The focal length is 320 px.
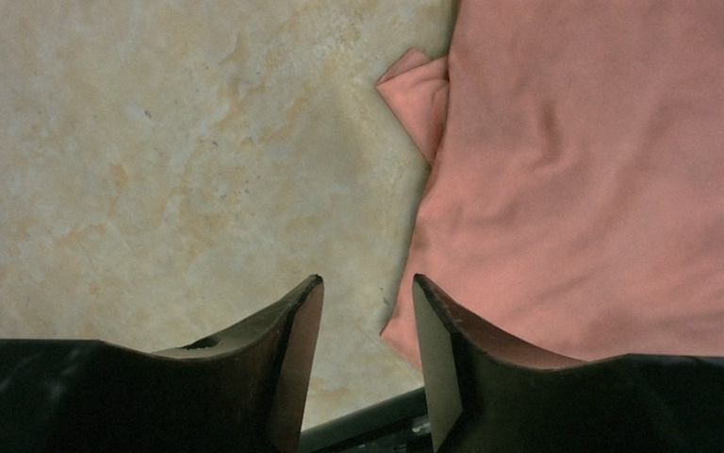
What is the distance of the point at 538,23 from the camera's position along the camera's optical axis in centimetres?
18.8

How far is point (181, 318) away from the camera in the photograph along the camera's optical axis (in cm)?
28.7

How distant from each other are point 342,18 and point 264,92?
2.94 inches

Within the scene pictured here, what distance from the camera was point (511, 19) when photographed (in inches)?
7.43

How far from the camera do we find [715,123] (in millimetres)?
182

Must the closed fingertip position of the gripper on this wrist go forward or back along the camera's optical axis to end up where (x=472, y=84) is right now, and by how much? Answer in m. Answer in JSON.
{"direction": "forward", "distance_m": 0.056}

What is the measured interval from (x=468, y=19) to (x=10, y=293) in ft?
1.485

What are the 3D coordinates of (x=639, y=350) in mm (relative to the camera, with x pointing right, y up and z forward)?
(193, -86, 220)

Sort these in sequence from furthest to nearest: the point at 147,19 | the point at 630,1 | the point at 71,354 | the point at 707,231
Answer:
the point at 147,19 → the point at 707,231 → the point at 630,1 → the point at 71,354

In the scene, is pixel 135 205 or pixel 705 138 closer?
pixel 705 138

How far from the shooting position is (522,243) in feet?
0.680

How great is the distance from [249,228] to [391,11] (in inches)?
7.44

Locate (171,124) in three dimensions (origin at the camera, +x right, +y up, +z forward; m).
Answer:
(-0.148, 0.079, 0.245)

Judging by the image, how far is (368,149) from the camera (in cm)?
23.4

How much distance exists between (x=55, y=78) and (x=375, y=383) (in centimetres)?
35.8

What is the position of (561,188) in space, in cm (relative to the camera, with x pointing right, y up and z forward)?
(12.5, 2.4, 19.8)

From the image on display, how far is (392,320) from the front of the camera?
24.4 cm

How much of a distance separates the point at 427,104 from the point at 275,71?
111mm

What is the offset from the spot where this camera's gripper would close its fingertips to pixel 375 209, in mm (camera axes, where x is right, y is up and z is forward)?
(8, 32, 105)

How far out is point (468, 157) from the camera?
0.657 feet

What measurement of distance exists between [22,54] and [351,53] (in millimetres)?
256

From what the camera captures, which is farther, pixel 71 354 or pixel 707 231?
pixel 707 231

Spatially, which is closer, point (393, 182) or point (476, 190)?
point (476, 190)

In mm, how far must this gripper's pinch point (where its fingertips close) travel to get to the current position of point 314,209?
121

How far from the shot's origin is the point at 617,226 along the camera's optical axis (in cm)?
19.8

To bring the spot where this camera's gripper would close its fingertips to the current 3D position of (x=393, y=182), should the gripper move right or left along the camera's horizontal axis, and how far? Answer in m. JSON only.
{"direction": "right", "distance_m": 0.022}

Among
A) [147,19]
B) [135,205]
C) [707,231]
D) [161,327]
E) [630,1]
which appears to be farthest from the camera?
[161,327]
